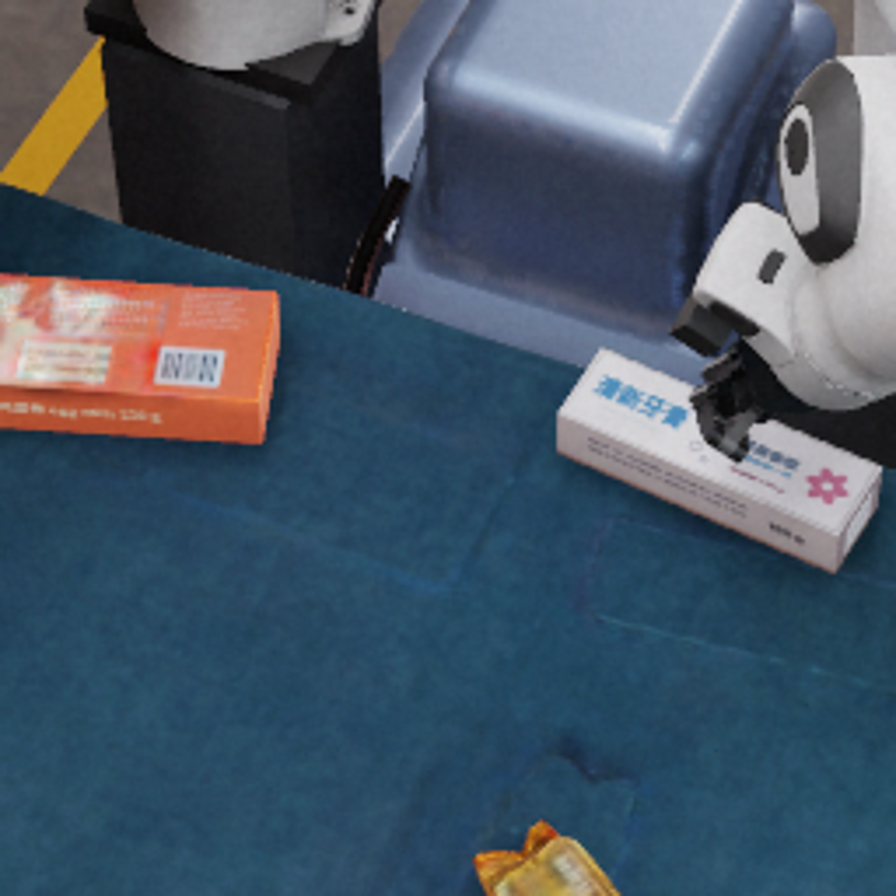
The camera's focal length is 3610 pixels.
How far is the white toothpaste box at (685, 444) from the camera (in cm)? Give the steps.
Physical size ≈ 20.0 cm
Edges: (570, 394), (867, 524)
Apparent size = √((867 - 570)² + (524 - 394)²) = 324 px
Distance from the camera = focal length · physical size / apparent size = 3610 · 20.0 / 324 = 222.8 cm
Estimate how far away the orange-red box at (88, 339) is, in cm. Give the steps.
Physical size ≈ 9.8 cm
Edges: (82, 433), (92, 280)
Apparent size = √((92 - 82)² + (433 - 280)²) = 153 px
Distance from the camera = focal length · physical size / apparent size = 3610 · 9.8 / 153 = 231.2 cm
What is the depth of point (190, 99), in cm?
245.7
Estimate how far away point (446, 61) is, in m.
2.43
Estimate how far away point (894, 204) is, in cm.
191.0
